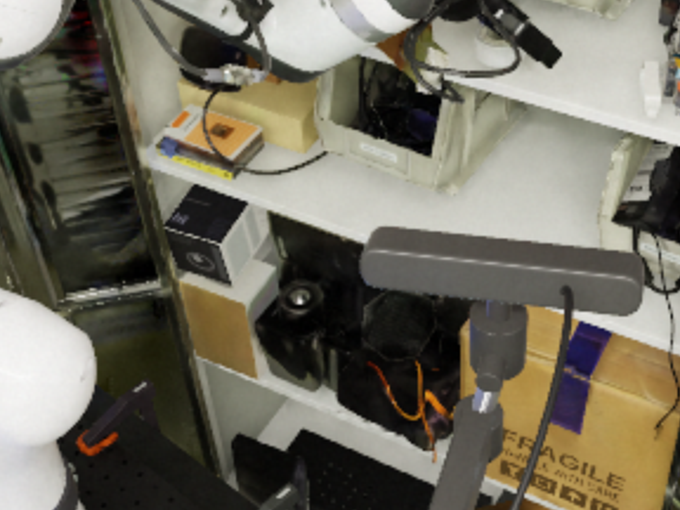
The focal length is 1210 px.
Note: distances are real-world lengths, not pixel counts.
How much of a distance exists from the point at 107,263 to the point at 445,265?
4.024 ft

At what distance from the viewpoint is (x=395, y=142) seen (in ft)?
5.534

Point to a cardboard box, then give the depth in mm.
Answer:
(216,334), 2015 mm

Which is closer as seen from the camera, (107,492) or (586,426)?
(107,492)

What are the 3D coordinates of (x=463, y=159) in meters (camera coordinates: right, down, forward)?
(0.174, -0.134, 1.701)

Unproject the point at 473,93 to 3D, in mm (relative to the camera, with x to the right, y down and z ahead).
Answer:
(179, -217, 1625)

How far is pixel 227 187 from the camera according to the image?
5.740 ft

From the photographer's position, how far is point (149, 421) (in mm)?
1393

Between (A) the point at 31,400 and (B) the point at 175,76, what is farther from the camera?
(B) the point at 175,76

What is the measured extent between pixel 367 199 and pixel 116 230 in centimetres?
40.8

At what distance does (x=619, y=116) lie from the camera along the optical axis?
4.265 feet

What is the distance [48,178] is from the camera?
1.762 meters

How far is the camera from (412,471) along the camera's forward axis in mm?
2416

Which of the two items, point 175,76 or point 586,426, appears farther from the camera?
point 175,76

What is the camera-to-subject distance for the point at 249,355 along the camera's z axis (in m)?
2.006

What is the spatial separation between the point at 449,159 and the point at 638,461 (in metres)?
0.489

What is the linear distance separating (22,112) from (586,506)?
0.987m

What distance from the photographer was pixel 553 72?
136.5 centimetres
